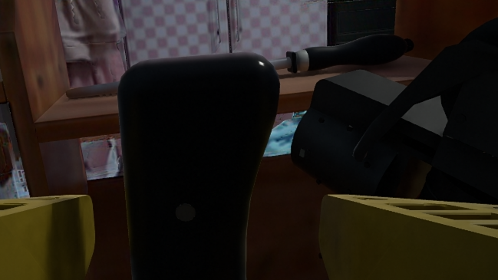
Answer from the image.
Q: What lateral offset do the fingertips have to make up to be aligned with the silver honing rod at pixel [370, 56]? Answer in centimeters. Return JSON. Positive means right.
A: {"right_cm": 14.4}
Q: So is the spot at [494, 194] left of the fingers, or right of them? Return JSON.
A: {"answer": "right"}
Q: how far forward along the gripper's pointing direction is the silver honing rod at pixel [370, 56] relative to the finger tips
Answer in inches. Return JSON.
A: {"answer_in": 10.3}
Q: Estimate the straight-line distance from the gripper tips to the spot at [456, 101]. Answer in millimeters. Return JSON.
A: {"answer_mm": 105}
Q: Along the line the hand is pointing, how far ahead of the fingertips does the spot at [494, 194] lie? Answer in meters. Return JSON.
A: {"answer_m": 0.044}
